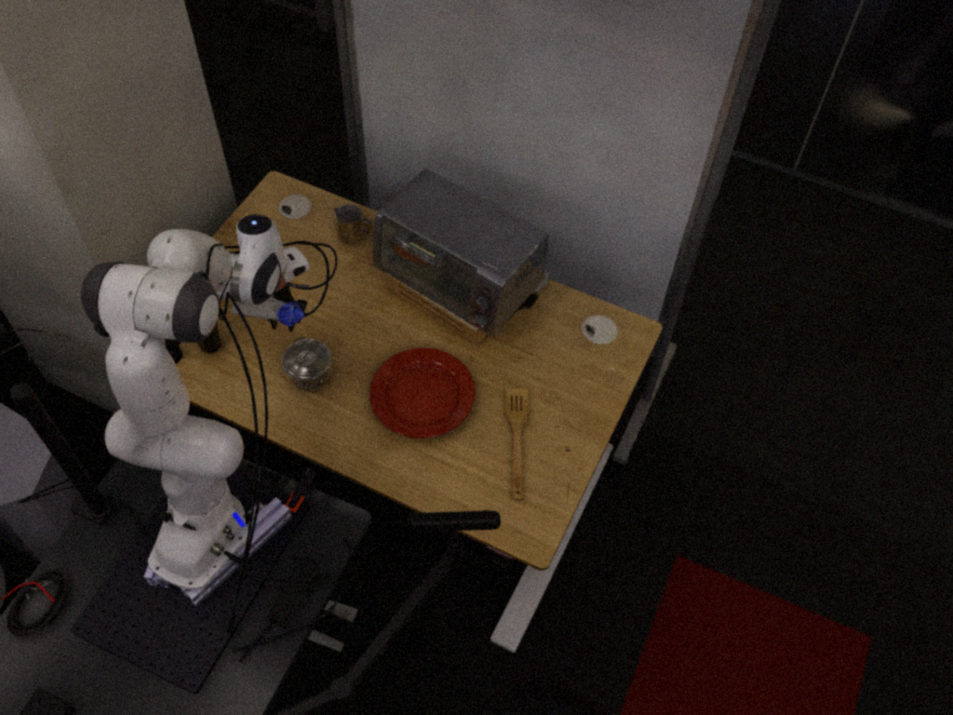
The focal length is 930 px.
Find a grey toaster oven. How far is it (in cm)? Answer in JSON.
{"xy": [432, 230], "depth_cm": 226.7}
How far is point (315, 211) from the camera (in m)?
2.623
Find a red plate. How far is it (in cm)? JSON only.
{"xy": [403, 386], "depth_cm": 229.8}
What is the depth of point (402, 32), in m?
2.372
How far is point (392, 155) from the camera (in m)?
2.735
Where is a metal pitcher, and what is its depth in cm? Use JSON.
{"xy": [347, 234], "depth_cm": 252.3}
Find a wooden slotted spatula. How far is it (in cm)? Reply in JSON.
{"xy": [516, 424], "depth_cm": 223.9}
